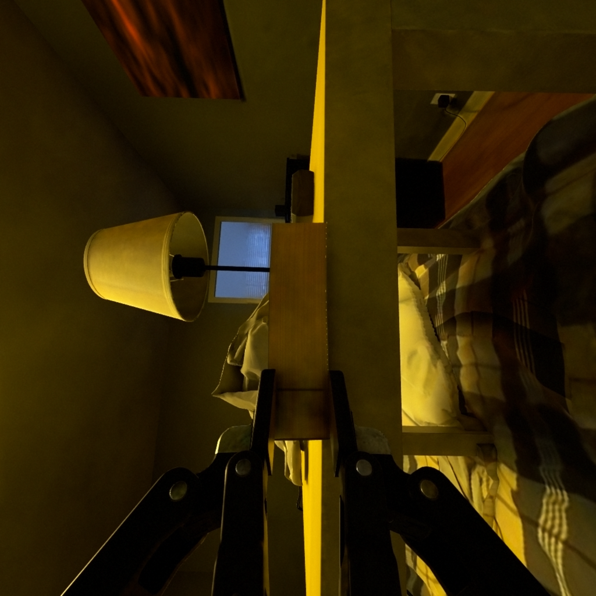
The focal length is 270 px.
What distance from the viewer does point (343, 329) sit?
0.566 ft

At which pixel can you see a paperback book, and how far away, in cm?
(302, 367), 13.0 cm

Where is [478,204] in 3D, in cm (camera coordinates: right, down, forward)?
(44.0, -22.7, 66.8)

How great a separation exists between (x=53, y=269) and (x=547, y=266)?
2048 mm

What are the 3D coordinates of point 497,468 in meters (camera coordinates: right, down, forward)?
(0.446, 0.380, 0.614)

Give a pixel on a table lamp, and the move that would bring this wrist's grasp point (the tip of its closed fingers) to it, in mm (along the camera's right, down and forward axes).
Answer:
(152, 257), offset (-253, -110, 342)

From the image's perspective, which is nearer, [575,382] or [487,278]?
[575,382]

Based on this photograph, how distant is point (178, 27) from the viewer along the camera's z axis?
1.319 m

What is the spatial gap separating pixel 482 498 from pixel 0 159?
212.9 cm

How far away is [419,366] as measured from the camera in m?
0.812

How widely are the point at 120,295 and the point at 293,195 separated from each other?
415 mm

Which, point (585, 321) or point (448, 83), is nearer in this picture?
point (448, 83)

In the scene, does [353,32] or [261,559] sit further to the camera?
[353,32]

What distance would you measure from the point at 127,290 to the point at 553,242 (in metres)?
0.720

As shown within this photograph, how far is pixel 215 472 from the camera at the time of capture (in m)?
0.091

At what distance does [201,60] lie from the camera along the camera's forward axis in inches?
58.01

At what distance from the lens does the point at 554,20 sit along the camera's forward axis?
0.203m

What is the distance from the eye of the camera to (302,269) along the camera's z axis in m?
0.139

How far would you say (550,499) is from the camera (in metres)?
0.491
